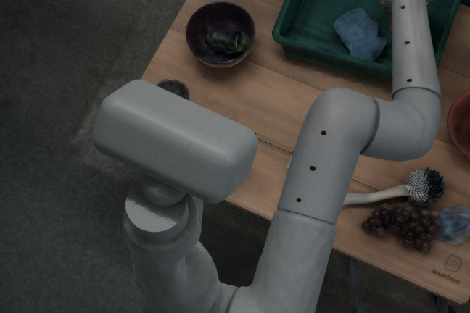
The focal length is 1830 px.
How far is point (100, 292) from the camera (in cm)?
406.1
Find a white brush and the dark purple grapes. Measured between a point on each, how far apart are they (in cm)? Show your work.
White brush: pixel (420, 195), depth ≈ 358.8 cm
Dark purple grapes: pixel (412, 225), depth ≈ 356.2 cm
Offset in the image plane ≈ 6.0 cm
Depth offset = 358.8 − 356.2 = 2.6 cm
Straight-line distance = √(offset in the image plane² + depth offset²) = √(6.0² + 2.6²) = 6.5 cm
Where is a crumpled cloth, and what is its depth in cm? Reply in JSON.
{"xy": [468, 222], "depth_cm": 359.3}
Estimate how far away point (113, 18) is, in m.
4.319
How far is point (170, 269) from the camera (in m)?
2.862
